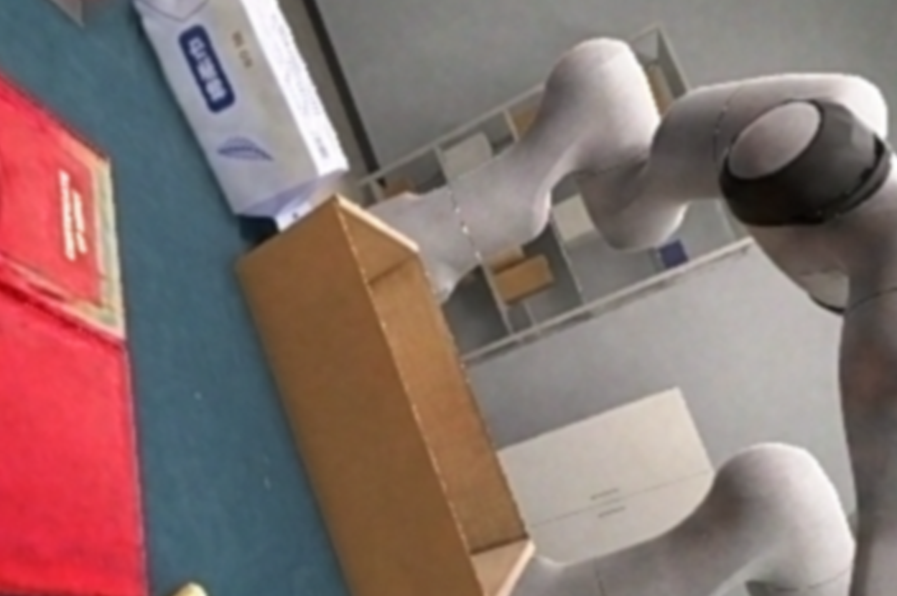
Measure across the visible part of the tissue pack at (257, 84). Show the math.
Physical size: about 12.9 cm
Edges: (184, 117), (303, 64)
Size in the image = sqrt((303 - 184)^2 + (117 - 64)^2) = 130 px
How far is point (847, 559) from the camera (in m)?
0.731
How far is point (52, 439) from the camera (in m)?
0.372
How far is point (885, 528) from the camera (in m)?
0.517
